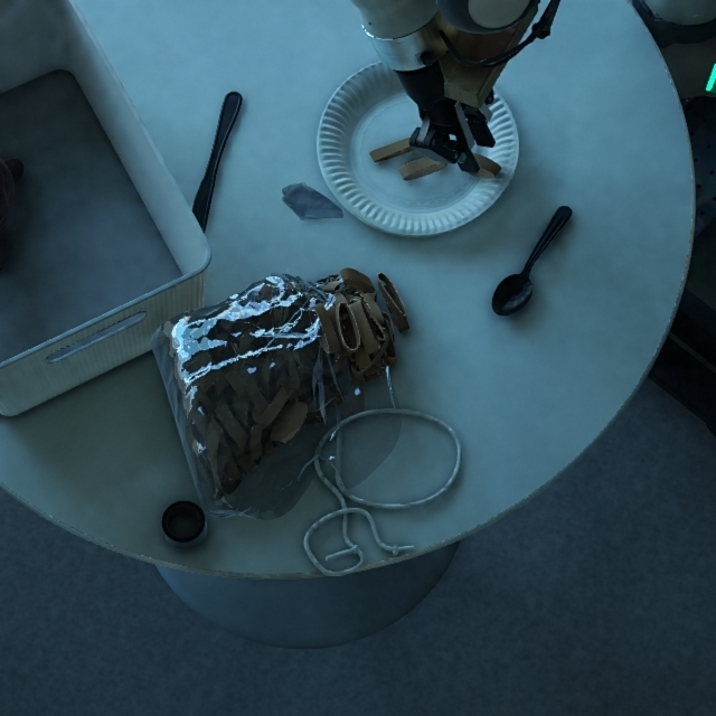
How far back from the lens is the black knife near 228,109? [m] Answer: 2.1 metres
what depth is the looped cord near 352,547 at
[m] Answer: 1.9 metres
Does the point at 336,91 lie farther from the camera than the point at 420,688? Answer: No
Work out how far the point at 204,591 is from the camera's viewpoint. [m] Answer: 3.0 metres
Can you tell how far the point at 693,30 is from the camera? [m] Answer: 2.2 metres
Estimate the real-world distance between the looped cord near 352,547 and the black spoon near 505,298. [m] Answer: 0.3 metres
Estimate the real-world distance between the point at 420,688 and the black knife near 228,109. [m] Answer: 1.2 metres
